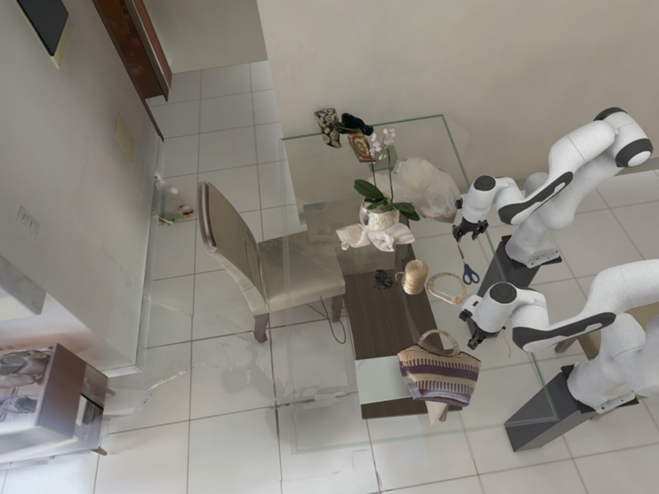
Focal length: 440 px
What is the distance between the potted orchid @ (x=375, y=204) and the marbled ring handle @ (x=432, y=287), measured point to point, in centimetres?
43 centimeters
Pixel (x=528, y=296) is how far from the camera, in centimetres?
125 centimeters
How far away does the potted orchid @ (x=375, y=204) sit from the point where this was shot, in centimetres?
190 centimeters
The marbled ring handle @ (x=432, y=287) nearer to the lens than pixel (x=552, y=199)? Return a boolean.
False
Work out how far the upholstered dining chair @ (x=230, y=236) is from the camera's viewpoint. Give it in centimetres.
209 centimeters
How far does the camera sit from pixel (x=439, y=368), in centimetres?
158 centimeters
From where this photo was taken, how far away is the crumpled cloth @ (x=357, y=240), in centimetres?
202 centimeters
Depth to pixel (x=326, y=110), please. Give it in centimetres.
235 centimeters
